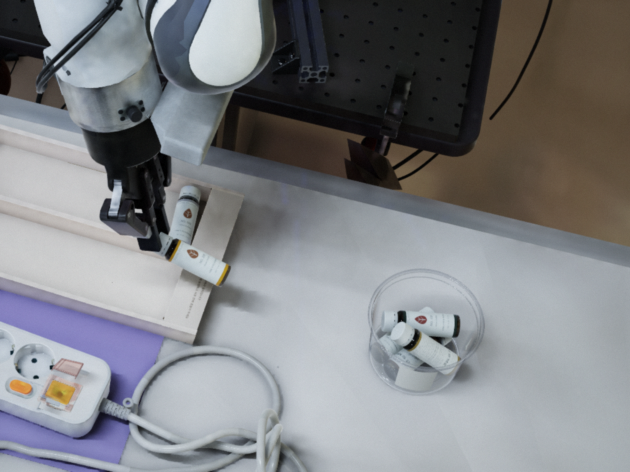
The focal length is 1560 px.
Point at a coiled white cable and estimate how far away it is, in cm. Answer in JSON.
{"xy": [267, 442], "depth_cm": 143.9}
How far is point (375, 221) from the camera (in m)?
1.701
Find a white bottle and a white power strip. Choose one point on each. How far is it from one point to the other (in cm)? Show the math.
White bottle: at (434, 352), depth ≈ 156.6 cm
White power strip: at (26, 373), depth ≈ 152.2 cm
Gap in the image plane ≈ 40.2 cm
Depth gap = 156.6 - 152.2 = 4.4 cm
Total distance = √(gap in the image plane² + depth gap²) = √(40.2² + 4.4²) = 40.4 cm
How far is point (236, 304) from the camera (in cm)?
162.2
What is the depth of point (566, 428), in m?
1.587
